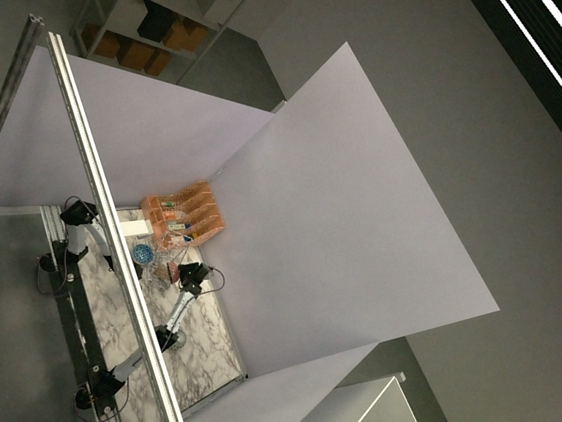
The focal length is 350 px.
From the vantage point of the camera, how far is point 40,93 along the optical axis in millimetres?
1137

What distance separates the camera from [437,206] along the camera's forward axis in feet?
4.45

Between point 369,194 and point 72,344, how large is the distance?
1.45 metres

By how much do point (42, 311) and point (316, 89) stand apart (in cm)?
156.8

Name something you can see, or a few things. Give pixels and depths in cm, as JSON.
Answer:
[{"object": "blue triangle patterned bowl", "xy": [143, 257], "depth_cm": 194.7}]

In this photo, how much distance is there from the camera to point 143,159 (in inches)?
67.47

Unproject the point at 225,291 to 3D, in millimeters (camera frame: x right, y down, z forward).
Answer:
(-342, 497, 2172)

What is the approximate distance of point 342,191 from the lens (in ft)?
5.33

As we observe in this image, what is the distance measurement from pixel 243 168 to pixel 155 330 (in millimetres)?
994

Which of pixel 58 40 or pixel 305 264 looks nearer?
pixel 58 40

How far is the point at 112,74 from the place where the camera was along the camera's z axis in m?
1.19

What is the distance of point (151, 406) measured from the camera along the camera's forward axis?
5.377ft

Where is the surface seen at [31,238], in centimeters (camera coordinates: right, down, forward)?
(-114.5, 12.6, 160.5)

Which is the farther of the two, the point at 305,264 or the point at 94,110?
the point at 305,264

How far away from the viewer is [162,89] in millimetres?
1342

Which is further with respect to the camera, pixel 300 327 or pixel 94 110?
pixel 300 327

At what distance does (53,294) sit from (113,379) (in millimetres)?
476

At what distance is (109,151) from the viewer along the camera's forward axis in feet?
5.08
